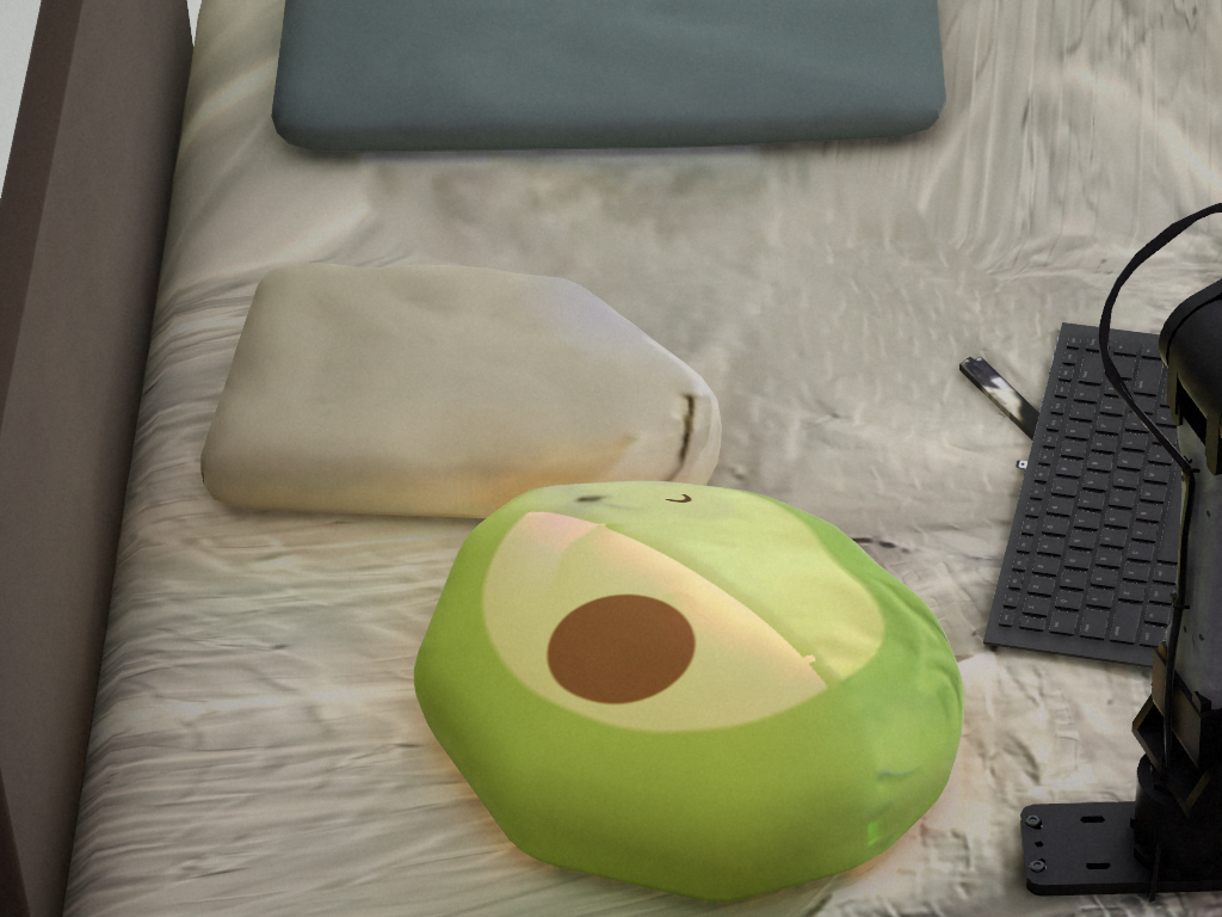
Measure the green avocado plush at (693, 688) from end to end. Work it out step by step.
True span: about 35.0 cm
Edge pixels: (428, 626), (958, 750)
Span in pixels = sqrt((958 - 428)^2 + (750 - 626)^2) = 544 px
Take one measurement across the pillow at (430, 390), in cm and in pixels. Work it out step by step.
True span: about 34.4 cm
Edge pixels: (225, 383), (717, 401)
Span in pixels = sqrt((717 - 225)^2 + (401 - 383)^2) = 492 px
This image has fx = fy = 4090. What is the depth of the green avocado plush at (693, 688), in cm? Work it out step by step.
Depth = focal length * true span / span in pixels = 4090 * 35.0 / 544 = 263.1 cm
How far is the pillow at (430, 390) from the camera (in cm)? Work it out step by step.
Depth = focal length * true span / span in pixels = 4090 * 34.4 / 492 = 286.0 cm
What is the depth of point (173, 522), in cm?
284.1
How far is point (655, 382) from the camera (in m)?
2.826
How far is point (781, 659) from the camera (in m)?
2.557
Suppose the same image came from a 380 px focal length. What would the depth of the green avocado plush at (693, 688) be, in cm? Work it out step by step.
Depth = focal length * true span / span in pixels = 380 * 35.0 / 544 = 24.4 cm
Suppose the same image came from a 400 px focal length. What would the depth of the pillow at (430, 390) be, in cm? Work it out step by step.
Depth = focal length * true span / span in pixels = 400 * 34.4 / 492 = 28.0 cm
